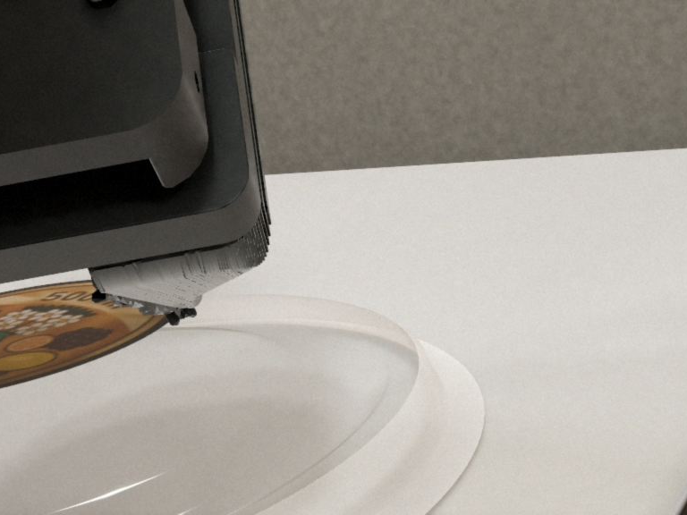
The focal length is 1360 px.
<question>Checking: how far is the point at <215, 229> from my camera right now?
a: 8.2in
b: 5.8in
c: 4.2in
d: 11.6in</question>
<answer>b</answer>
<question>Camera-to-point at <106, 239> range?
a: 5.8in
b: 0.6in
c: 1.2in
d: 2.7in</question>
<answer>a</answer>
<question>whether the point at <615, 150> is farther from the viewer than the point at <32, 177>
a: No
b: Yes</question>
<answer>b</answer>
<question>The point at <606, 102> is how far from the camera?
a: 8.6in
b: 15.8in
c: 2.5in
d: 4.7in</question>
<answer>b</answer>
<question>does the camera sit more than 5in from the point at <33, 376>
a: Yes
b: No</question>
<answer>a</answer>
<question>For this image, is the point at <339, 150> less than 30in away from the camera?
a: Yes
b: No</question>
<answer>a</answer>
